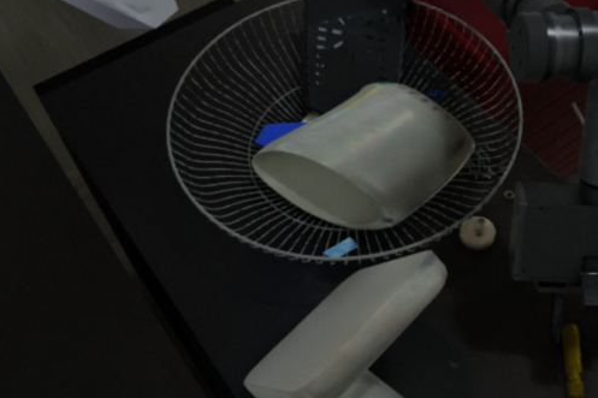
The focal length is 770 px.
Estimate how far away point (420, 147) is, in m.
0.878
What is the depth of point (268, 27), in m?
1.135
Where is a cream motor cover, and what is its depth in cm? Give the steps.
Pixel: (357, 165)
Opposite edges: (296, 205), (449, 113)
Span in the image = sqrt((449 - 296)**2 + (205 - 113)**2) = 179 px
True span ~ 21.1 cm
Distance = focal length * true span / span in the image = 770 * 21.1 / 179 = 90.8 cm
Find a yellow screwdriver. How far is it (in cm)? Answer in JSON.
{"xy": [574, 370], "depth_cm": 78.5}
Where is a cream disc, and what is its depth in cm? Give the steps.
Pixel: (471, 233)
Opposite edges: (459, 233), (495, 233)
Span in the image = 495 - 459 = 36 px
True span ~ 4.1 cm
Distance = focal length * true span / span in the image = 770 * 4.1 / 36 = 87.7 cm
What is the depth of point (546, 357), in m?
0.810
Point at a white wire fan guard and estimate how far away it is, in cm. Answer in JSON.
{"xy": [169, 128], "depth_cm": 90.0}
